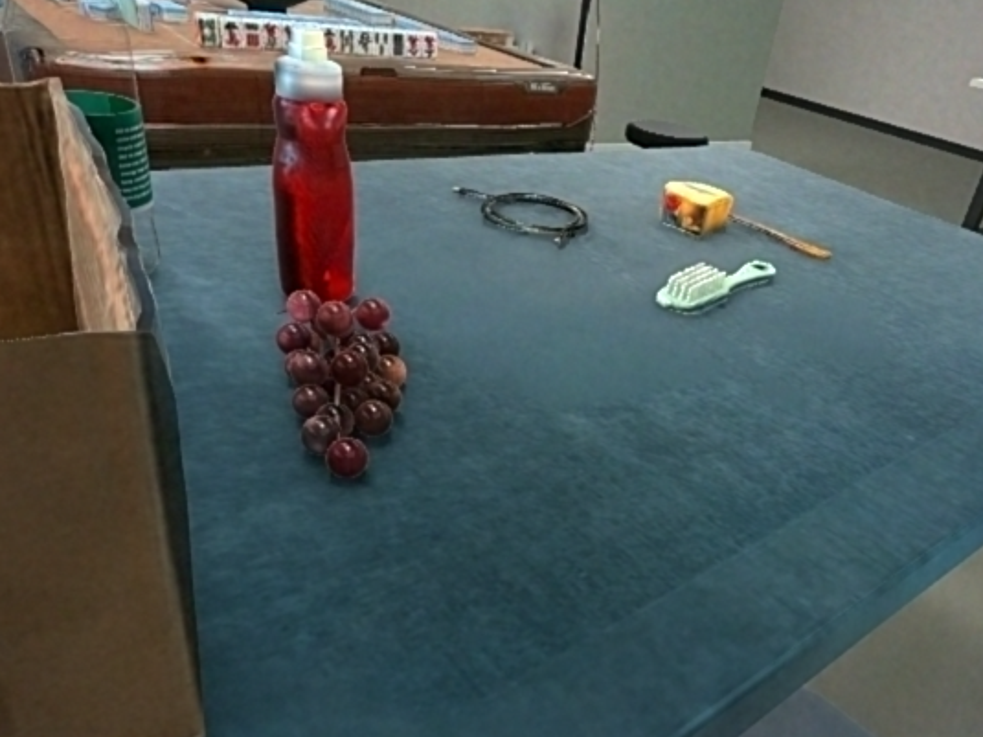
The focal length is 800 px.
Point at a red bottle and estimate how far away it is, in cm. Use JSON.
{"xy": [320, 131], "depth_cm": 49.4}
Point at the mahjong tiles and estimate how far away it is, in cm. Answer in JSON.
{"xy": [212, 32], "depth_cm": 127.8}
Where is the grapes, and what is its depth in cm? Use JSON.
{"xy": [362, 401], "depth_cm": 42.7}
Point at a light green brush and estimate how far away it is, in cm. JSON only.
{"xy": [704, 291], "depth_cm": 65.2}
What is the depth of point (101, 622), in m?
0.214
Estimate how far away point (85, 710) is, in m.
0.228
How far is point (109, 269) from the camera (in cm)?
26.6
